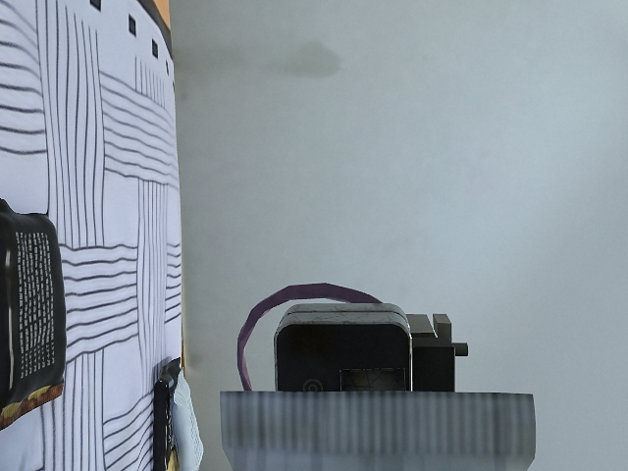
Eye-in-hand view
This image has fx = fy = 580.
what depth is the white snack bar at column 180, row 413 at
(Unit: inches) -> That's 19.7 in.
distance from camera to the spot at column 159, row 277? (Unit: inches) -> The camera is 20.4 in from the spot at column 159, row 277.
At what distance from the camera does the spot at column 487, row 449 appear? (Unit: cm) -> It's roughly 7.7 cm from the lens.
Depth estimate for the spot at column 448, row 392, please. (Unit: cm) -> 7.8 cm.
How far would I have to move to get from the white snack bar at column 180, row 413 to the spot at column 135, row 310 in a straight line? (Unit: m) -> Straight line: 0.104 m.
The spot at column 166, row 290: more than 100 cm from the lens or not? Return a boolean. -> False
